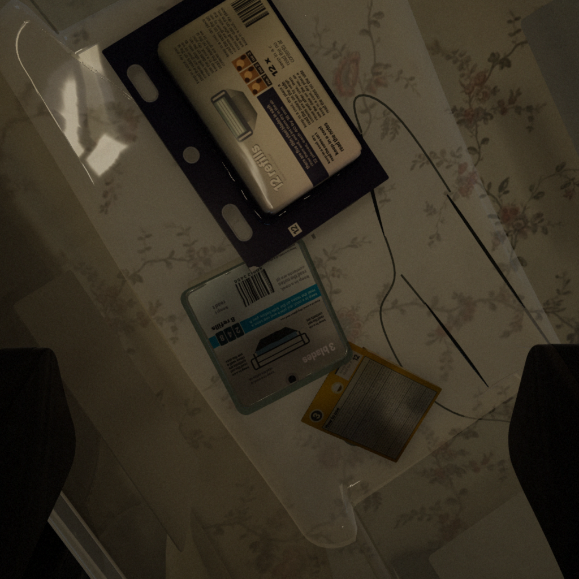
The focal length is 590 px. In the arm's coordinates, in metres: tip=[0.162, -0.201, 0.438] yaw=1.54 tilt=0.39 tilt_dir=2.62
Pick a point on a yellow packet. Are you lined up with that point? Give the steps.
Yellow packet: at (385, 421)
Spot straight below the gripper: (196, 218)
Gap right in the image ≈ 0.160 m
Gap up in the image ≈ -0.177 m
Image right, in the arm's axes = (cos(yaw), sin(yaw)) = (cos(1.54), sin(1.54)) = (0.031, 1.000)
Image up, in the arm's axes = (-sin(yaw), cos(yaw)) = (-1.000, 0.031)
Move = gap right × image right + gap up × image up = 0.160 × (0.031, 1.000) + (-0.177) × (-1.000, 0.031) = (0.182, 0.155) m
Target = tip + move = (0.162, -0.201) + (0.182, 0.155) = (0.344, -0.046) m
Distance to move = √(0.182² + 0.155²) = 0.239 m
Lined up (within 0.02 m)? 0.239 ≥ 0.02, so no
